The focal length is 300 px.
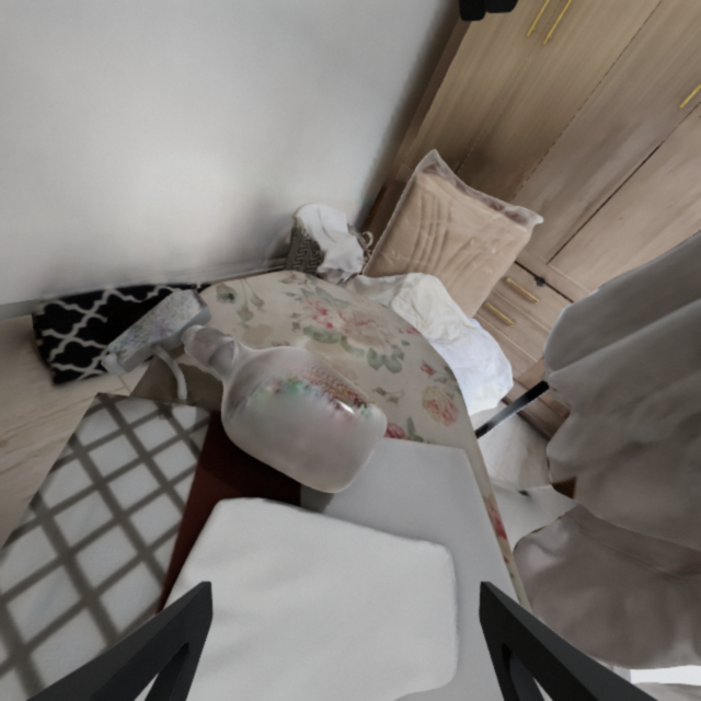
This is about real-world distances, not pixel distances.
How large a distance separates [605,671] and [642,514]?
317mm

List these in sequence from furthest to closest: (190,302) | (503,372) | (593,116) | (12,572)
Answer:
(593,116) → (503,372) → (190,302) → (12,572)

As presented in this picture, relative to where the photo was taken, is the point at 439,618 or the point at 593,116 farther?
the point at 593,116

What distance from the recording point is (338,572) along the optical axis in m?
0.196

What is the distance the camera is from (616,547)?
319 mm

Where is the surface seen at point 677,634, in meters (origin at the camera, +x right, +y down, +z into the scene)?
(0.310, 0.270, 0.286)

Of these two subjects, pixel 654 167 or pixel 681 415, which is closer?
pixel 681 415

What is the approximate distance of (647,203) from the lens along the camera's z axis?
52.06 inches

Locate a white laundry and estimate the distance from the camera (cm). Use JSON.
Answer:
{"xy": [325, 221], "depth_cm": 160.3}

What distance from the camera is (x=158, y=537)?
0.601 feet

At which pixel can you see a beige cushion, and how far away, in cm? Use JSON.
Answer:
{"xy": [480, 244], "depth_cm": 101.9}

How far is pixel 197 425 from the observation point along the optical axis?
0.777 feet

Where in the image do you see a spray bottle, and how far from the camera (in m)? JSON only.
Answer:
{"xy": [318, 445], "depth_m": 0.202}

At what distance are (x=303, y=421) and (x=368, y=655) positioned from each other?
142 mm

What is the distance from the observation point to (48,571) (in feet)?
0.513

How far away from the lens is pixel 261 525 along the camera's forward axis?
0.199 metres

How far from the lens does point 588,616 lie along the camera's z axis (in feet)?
1.095

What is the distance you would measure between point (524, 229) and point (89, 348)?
1.643 m

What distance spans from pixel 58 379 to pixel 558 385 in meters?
1.443

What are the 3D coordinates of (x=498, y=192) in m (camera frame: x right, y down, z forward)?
(0.799, -0.852, 1.626)
